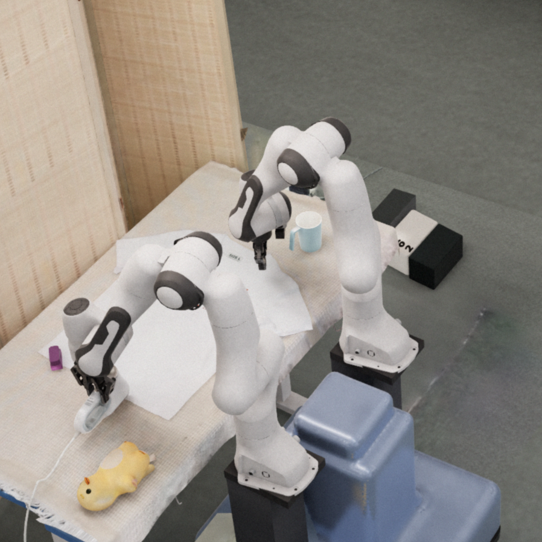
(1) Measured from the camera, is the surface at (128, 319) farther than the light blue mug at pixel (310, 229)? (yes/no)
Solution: No.
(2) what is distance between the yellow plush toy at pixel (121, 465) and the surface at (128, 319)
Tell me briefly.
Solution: Best guess: 45 centimetres.
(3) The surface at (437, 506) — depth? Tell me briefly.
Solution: Maybe 442 centimetres.
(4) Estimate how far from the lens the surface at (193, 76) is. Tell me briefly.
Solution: 485 centimetres from the camera.
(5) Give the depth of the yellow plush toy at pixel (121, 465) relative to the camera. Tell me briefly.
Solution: Approximately 395 centimetres.
